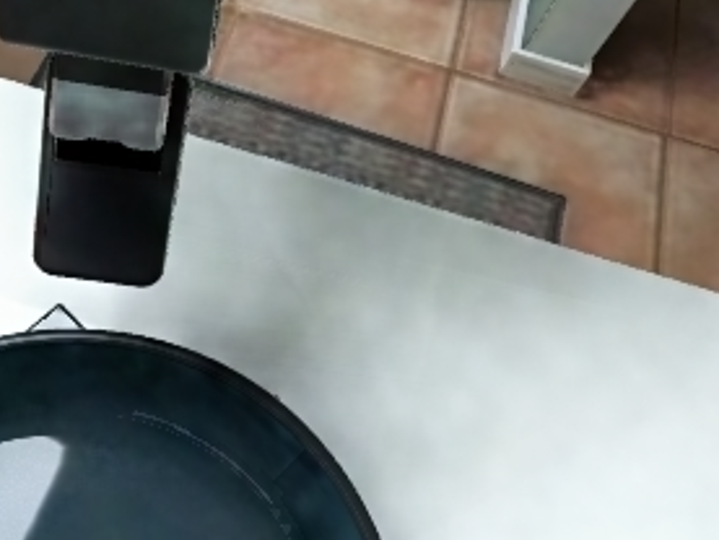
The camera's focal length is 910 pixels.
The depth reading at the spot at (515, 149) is 140 centimetres.
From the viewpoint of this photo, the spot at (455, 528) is 22 centimetres away.
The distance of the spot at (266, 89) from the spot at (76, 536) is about 121 centimetres.
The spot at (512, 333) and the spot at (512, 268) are 2 centimetres apart.
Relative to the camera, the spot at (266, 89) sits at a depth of 135 centimetres.
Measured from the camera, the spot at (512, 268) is 25 centimetres away.
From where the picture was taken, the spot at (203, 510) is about 19 centimetres away.
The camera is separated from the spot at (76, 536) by 18 centimetres.
